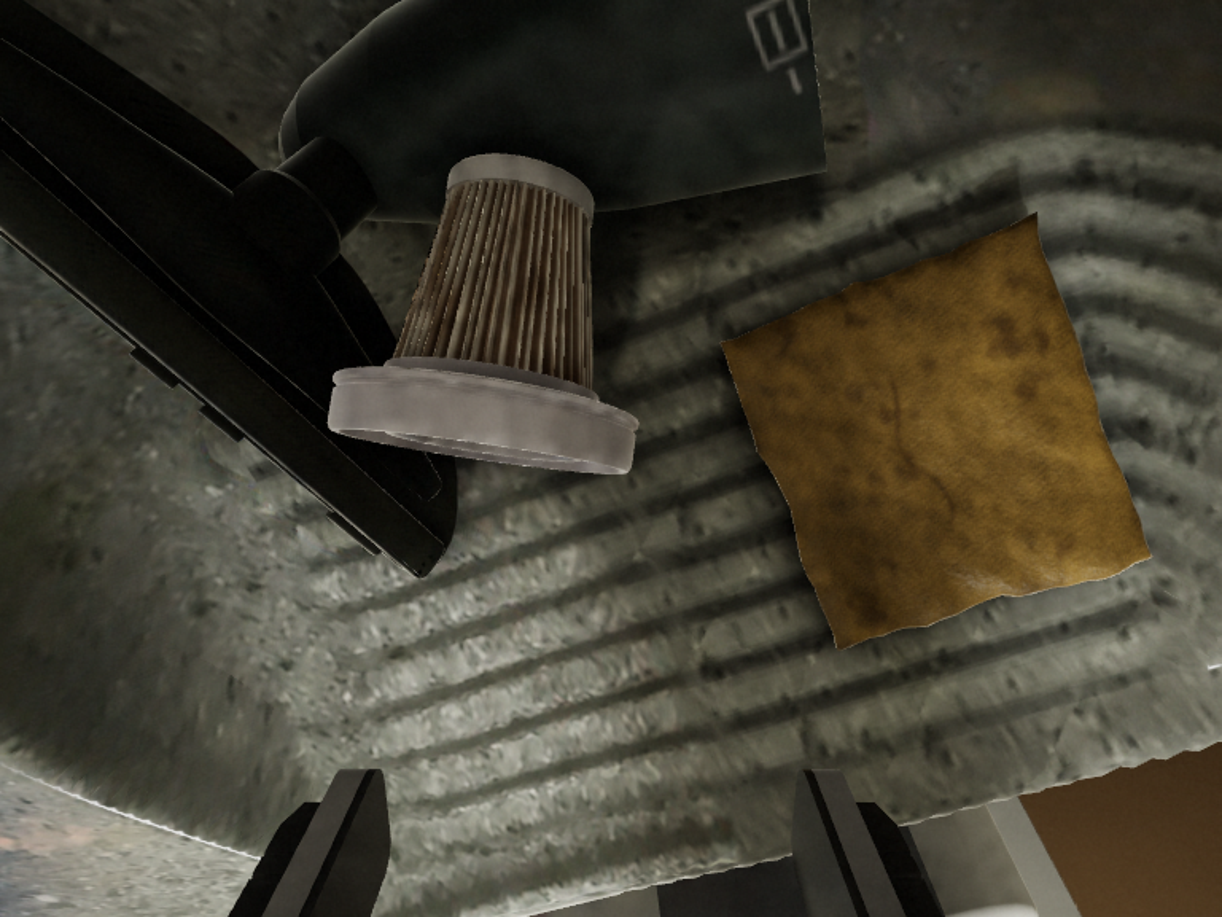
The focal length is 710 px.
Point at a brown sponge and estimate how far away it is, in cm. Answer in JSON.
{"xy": [995, 487], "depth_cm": 26.2}
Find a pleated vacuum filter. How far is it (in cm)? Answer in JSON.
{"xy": [529, 394], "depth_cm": 19.8}
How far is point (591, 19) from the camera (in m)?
0.210
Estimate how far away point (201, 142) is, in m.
0.241
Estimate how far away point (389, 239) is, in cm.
32.9
